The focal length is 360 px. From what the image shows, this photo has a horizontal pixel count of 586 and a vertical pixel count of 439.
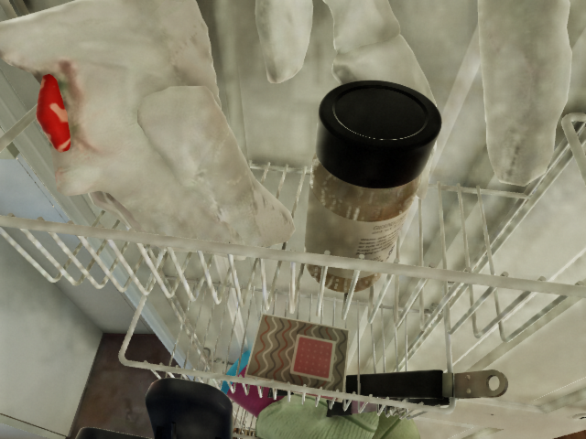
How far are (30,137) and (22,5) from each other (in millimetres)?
177

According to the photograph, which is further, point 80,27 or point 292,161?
point 292,161

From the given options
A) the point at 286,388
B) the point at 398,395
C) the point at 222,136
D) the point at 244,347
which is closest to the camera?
the point at 222,136

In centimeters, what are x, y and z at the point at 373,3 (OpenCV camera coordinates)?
(3.2, -8.7, 14.7)

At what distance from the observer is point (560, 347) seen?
1.459 feet

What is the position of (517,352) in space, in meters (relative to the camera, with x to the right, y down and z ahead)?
(0.292, 0.173, 0.472)

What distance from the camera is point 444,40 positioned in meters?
0.189

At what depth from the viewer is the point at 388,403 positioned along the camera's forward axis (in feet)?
0.933

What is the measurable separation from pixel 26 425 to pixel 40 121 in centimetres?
129.8

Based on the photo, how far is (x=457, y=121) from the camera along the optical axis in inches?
9.06

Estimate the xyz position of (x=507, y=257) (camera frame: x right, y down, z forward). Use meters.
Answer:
(0.187, 0.033, 0.317)

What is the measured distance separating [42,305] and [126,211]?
1.189m

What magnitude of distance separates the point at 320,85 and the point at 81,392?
1.537 meters

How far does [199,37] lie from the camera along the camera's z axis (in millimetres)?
176

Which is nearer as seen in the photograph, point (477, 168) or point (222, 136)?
point (222, 136)

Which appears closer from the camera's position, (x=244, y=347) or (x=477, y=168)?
(x=477, y=168)

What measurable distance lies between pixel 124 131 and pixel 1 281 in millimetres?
1081

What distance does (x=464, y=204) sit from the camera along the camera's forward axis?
27.9 cm

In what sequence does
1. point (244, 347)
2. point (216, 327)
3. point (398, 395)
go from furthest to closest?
point (244, 347) → point (216, 327) → point (398, 395)

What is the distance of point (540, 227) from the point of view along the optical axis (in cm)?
28.2

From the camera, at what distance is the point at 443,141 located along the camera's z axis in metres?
0.242

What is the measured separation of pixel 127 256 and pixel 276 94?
280 mm

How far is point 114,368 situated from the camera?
4.580 feet
